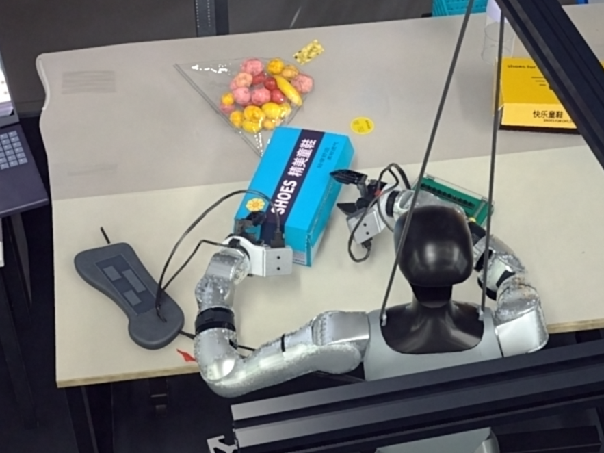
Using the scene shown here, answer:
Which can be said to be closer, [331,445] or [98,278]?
[331,445]

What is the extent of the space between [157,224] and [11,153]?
47.1 cm

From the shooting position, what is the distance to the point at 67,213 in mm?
2667

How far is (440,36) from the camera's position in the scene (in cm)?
297.7

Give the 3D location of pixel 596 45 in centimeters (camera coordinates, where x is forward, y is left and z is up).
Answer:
(295.9, -60.0, 36.8)

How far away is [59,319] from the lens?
8.234 feet

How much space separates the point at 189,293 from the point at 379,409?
4.660 ft

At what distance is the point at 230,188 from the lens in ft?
8.875

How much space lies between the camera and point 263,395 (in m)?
3.335

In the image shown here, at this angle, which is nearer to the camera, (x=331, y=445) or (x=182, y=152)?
(x=331, y=445)

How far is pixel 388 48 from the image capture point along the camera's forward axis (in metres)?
2.955

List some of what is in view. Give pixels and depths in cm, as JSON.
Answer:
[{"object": "dark grey handheld controller", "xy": [108, 269], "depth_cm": 254.7}]

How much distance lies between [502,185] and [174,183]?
2.001 feet

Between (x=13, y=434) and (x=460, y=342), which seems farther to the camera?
(x=13, y=434)

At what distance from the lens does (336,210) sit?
2670mm

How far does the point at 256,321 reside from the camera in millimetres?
2506

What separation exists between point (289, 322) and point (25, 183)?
708 millimetres

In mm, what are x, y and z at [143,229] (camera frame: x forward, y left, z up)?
(2641, 287, -6)
